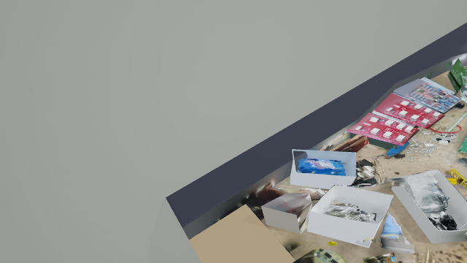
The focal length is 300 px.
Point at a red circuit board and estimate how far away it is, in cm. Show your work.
Position in the image: (406, 106)
Opposite edges: (382, 101), (437, 121)
Size in pixels = √((437 − 382)² + (121 − 101)²) = 59 px
Actual size ≈ 19.8 cm
Depth = focal length × actual size ÷ size in pixels = 300 × 19.8 ÷ 59 = 100.7 cm
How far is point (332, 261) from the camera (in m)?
0.726
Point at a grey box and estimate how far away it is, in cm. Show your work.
Position in the image: (293, 217)
Opposite edges: (286, 193), (288, 230)
Size in pixels = √((288 − 286)² + (230 − 193)²) = 37 px
Actual size ≈ 10.0 cm
Depth = focal length × actual size ÷ size in pixels = 300 × 10.0 ÷ 37 = 81.1 cm
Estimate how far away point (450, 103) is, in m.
1.035
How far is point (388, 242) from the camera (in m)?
0.733
